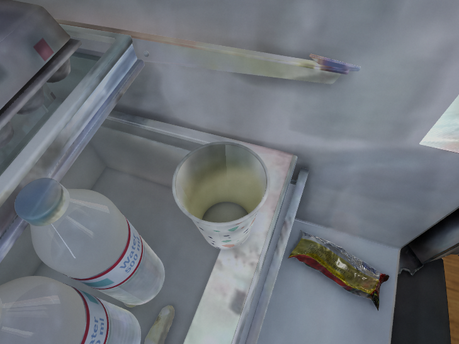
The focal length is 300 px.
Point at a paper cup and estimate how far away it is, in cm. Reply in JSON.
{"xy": [205, 180], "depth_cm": 33.9}
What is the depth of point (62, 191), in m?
0.178
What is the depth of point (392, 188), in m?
0.402
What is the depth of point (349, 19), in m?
0.247
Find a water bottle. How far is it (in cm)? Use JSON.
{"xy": [93, 240], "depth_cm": 19.8}
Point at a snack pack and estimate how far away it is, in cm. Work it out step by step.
Position in the image: (347, 263)
Edge pixels: (333, 280), (349, 253)
Size in the image = √((349 - 333)² + (280 - 253)²) = 31 px
Actual size ≈ 5.4 cm
Distance = focal length · actual size / size in the image = 300 · 5.4 / 31 = 52.3 cm
